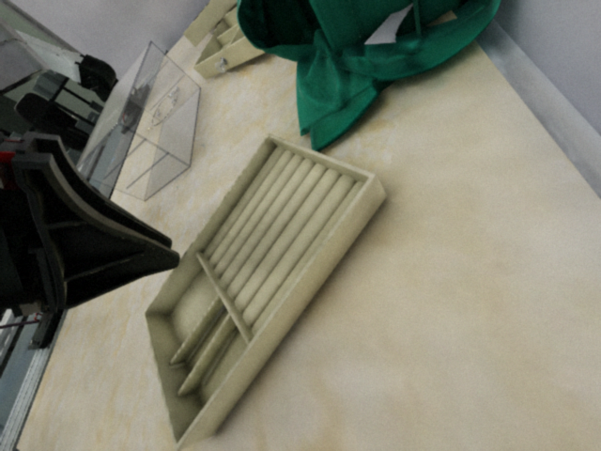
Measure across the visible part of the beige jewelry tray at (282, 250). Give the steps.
Actual span ≈ 23.4 cm
Edge pixels: (161, 392), (331, 157)
Span in the image = √((331 - 161)² + (392 - 157)²) = 290 px
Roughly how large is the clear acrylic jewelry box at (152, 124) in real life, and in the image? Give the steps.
Actual span ≈ 26.4 cm
Edge pixels: (121, 191), (180, 67)
Span in the image = √((180 - 121)² + (191 - 67)²) = 137 px
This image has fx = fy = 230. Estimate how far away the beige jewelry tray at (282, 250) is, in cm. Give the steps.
Depth = focal length · actual span / span in the image = 230 · 23.4 / 290 = 18.6 cm
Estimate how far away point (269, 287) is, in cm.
17.7
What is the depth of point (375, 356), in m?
0.137
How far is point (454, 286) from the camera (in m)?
0.128
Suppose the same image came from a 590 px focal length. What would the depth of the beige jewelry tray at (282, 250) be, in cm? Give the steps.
Depth = focal length · actual span / span in the image = 590 · 23.4 / 290 = 47.6 cm
